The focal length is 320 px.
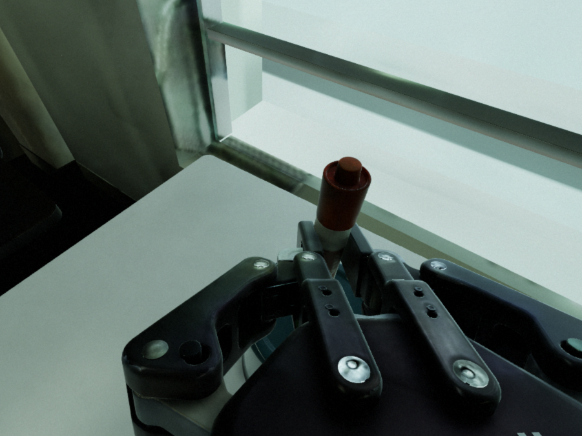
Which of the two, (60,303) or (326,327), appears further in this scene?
(60,303)

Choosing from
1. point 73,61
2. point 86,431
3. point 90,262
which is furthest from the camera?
point 73,61

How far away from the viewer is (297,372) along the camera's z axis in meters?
0.08

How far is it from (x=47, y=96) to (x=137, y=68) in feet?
2.36

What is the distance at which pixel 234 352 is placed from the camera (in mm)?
105

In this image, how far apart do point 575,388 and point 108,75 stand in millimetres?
1047

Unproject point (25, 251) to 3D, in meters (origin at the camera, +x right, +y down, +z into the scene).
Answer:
(-1.082, 0.138, 1.291)

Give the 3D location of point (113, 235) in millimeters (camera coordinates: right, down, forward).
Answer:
(-202, 20, 363)

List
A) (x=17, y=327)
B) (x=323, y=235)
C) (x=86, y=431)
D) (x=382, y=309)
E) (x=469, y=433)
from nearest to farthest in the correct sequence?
1. (x=469, y=433)
2. (x=382, y=309)
3. (x=323, y=235)
4. (x=86, y=431)
5. (x=17, y=327)

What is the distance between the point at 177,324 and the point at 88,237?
340 millimetres

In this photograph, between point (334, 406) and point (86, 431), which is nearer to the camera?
point (334, 406)

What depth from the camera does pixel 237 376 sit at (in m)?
0.28

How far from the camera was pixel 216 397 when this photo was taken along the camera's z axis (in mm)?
75

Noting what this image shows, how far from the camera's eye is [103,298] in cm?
31.5

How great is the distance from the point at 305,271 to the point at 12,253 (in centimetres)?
163.2

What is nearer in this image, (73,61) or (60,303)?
(60,303)

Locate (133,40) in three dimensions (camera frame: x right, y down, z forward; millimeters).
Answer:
(-352, -397, 704)

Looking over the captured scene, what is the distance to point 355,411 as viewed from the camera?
0.06 metres

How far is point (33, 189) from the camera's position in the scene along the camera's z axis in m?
0.37

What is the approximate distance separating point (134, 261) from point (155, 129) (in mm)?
658

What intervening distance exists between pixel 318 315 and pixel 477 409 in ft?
0.12

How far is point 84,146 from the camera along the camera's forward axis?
130.8cm

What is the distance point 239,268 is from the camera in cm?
11.3
